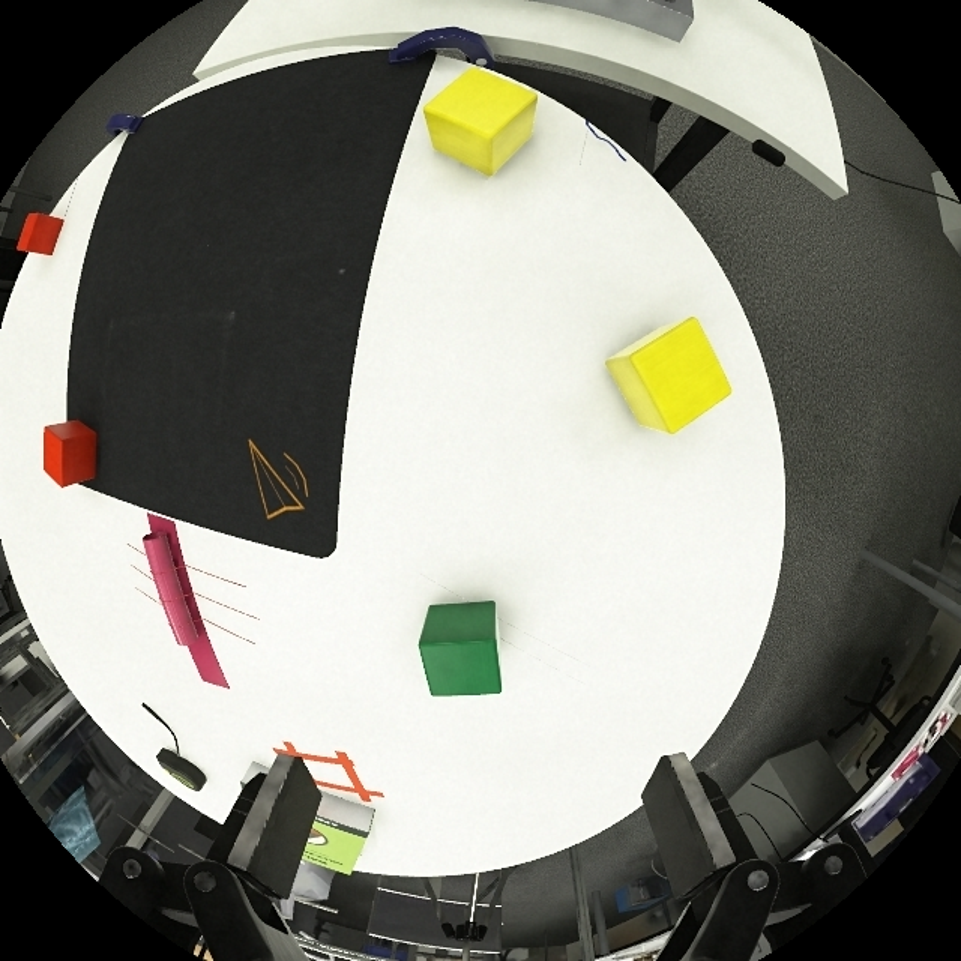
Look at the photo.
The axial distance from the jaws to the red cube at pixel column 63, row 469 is 13.3 cm.
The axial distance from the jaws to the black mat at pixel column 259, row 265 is 17.3 cm.
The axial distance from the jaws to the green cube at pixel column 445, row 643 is 12.2 cm.
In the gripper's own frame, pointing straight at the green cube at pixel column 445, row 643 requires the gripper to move down.
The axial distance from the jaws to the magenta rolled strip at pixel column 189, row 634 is 16.1 cm.
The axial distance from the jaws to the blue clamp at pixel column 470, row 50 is 16.0 cm.
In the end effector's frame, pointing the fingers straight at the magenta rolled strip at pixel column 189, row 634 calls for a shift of 27.7 cm left and 11.3 cm down.
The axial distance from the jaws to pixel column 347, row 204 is 17.1 cm.
